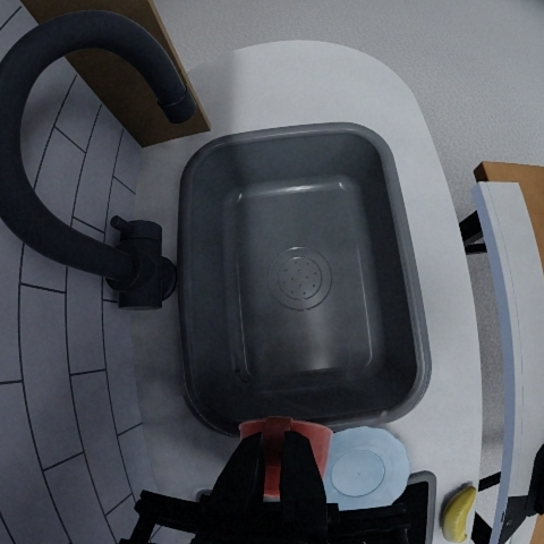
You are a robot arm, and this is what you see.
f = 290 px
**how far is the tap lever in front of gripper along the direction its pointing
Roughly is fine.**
0.08m

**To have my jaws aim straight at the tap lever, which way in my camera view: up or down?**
up

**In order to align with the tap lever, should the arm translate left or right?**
left

